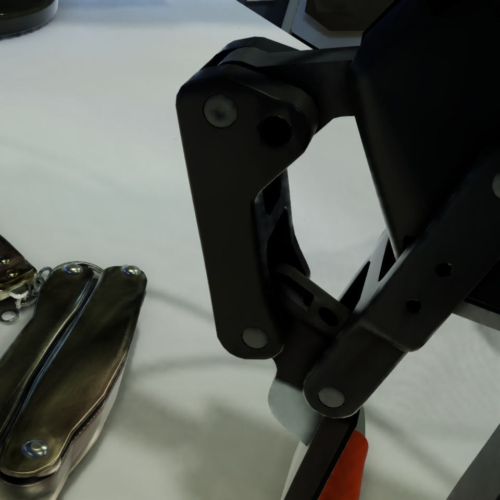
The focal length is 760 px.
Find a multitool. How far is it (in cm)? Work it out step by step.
Location: (61, 351)
Edge pixels: (5, 351), (106, 418)
Span in the image = √((106 − 5)² + (418 − 351)²) = 121 px
True span ≈ 3.5 cm
Depth = focal length × true span ÷ span in the image = 760 × 3.5 ÷ 121 = 22.0 cm
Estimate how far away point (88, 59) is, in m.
0.46
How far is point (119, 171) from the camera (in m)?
0.35
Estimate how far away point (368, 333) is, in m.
0.14
